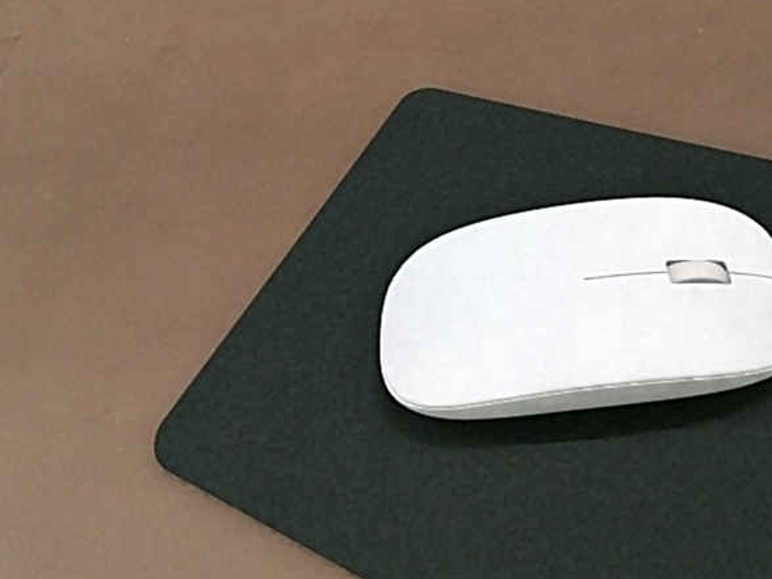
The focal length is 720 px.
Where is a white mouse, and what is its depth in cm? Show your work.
Location: (479, 300)
Endpoints: (577, 203), (600, 406)
Apparent size = √((600 − 577)² + (406 − 203)²) = 204 px
Actual size ≈ 5.7 cm
Distance = focal length × actual size / apparent size = 720 × 5.7 / 204 = 20.1 cm
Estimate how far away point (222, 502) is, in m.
0.20
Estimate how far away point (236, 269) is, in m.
0.25
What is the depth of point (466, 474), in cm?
18.8
